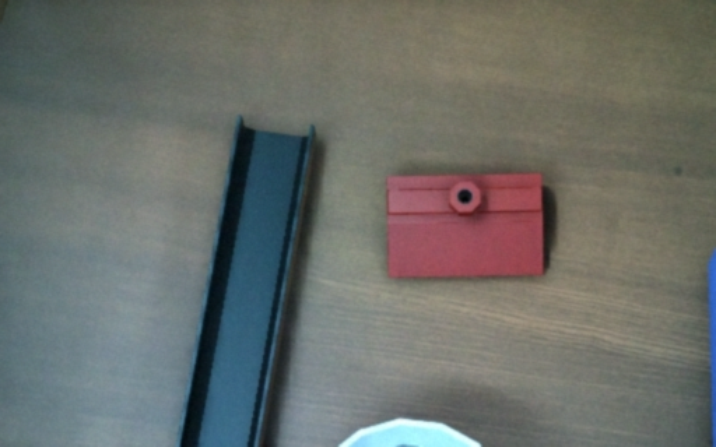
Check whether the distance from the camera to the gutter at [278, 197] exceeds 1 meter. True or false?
True
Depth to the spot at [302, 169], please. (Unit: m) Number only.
1.44
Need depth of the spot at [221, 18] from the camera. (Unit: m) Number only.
1.51
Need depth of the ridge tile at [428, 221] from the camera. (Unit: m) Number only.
1.43
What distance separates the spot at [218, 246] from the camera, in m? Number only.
1.43
